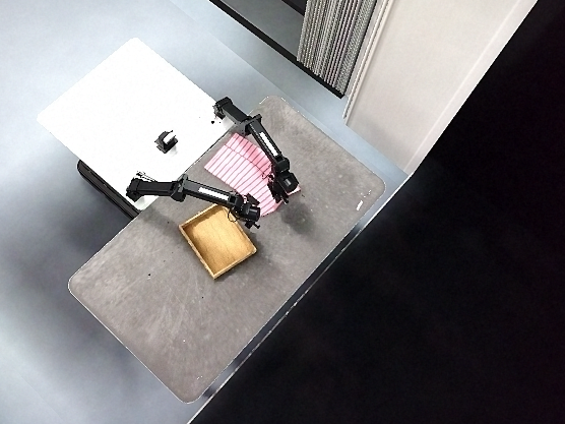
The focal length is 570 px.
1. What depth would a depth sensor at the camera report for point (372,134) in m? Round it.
3.6 meters
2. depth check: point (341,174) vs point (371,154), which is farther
Point (371,154)
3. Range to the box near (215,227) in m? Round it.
2.6 meters
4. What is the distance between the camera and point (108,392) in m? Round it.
3.0 meters
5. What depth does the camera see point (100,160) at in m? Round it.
2.7 meters
